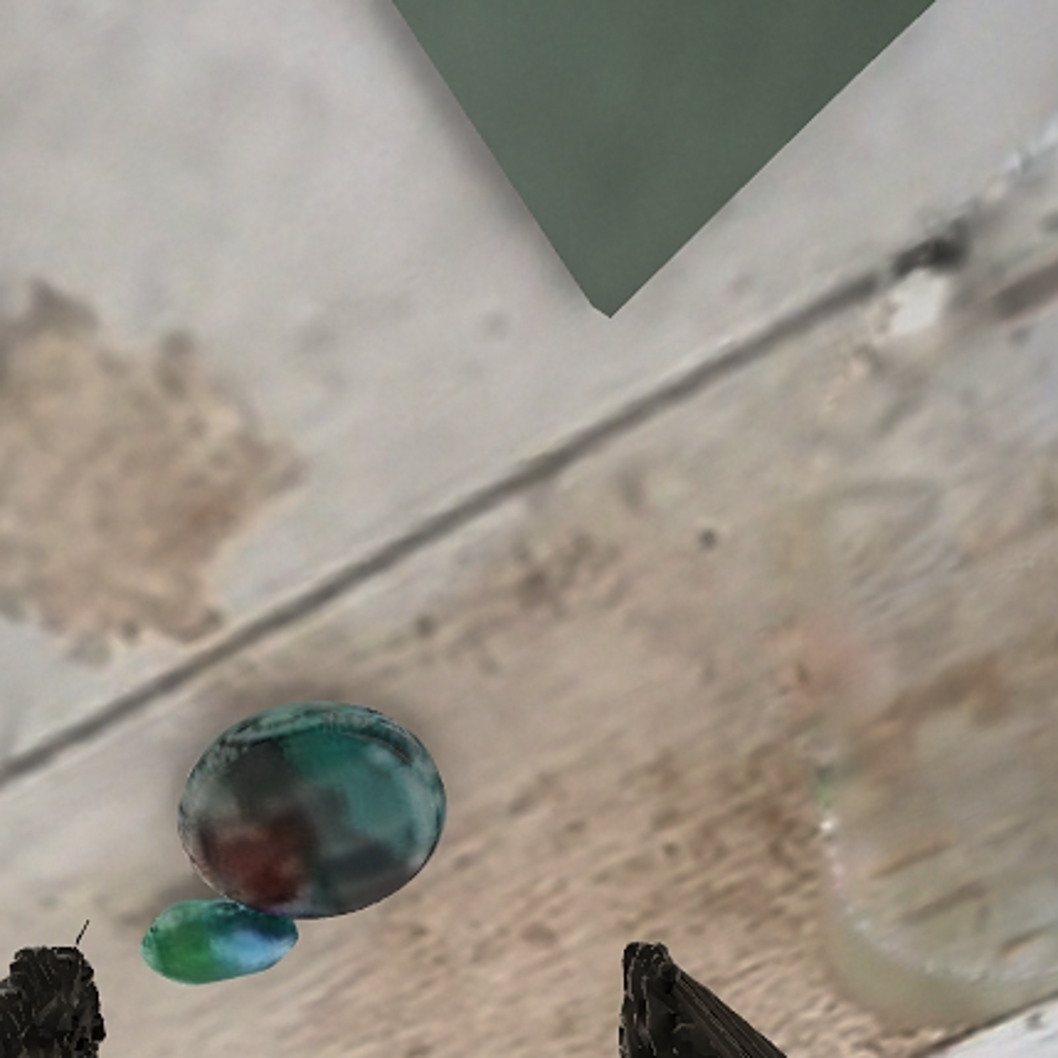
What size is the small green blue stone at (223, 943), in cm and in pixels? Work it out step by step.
Actual size ≈ 1.9 cm
Edge pixels: (141, 943), (295, 943)
Size in pixels = 295 - 141 = 154 px
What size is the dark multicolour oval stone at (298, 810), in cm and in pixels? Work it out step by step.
Actual size ≈ 3.1 cm
Edge pixels: (177, 810), (446, 810)
Size in pixels = 446 - 177 = 269 px
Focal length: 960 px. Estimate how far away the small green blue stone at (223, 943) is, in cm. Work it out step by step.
Distance from the camera = focal length × actual size / size in pixels = 960 × 1.9 / 154 = 11.8 cm
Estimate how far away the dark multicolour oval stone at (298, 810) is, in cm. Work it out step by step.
Distance from the camera = focal length × actual size / size in pixels = 960 × 3.1 / 269 = 11.1 cm
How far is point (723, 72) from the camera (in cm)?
8.2
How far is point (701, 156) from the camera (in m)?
0.084
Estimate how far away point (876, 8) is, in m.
0.081
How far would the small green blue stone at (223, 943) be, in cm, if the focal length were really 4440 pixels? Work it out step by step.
Distance from the camera = focal length × actual size / size in pixels = 4440 × 1.9 / 154 = 54.8 cm
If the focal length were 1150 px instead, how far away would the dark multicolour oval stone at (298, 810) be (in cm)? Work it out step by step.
Distance from the camera = focal length × actual size / size in pixels = 1150 × 3.1 / 269 = 13.3 cm
